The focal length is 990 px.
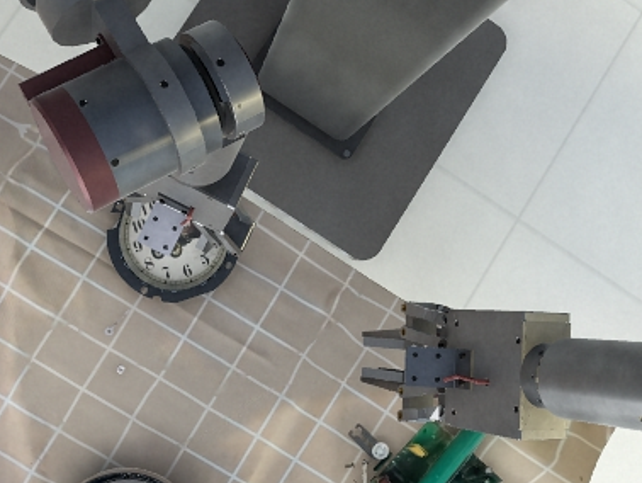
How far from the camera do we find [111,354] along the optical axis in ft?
3.01

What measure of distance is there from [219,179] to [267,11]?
0.83 metres

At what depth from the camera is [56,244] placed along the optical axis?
0.92 metres

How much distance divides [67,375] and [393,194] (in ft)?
2.24

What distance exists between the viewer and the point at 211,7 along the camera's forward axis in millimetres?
1442

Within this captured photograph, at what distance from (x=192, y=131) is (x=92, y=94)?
0.05 meters

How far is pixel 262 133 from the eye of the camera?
144.4 centimetres

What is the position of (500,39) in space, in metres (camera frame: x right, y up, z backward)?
(0.273, 0.307, -1.509)

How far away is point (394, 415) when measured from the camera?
3.124 ft

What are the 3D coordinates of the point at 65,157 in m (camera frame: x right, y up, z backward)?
(-0.125, 0.041, -0.486)

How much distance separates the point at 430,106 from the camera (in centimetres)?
148.6

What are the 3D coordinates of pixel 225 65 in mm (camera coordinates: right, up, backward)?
(-49, 90, -509)

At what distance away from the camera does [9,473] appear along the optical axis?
900 mm

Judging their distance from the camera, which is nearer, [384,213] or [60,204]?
[60,204]

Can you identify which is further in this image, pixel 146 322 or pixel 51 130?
pixel 146 322

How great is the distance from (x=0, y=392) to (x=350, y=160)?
0.70 metres

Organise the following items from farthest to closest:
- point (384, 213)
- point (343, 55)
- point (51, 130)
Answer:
1. point (384, 213)
2. point (343, 55)
3. point (51, 130)

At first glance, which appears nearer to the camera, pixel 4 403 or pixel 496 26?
pixel 4 403

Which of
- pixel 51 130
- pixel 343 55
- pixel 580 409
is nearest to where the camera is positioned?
pixel 51 130

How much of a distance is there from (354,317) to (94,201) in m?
0.48

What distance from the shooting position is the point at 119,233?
0.91 m

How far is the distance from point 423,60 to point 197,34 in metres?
0.48

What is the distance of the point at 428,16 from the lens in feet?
2.82
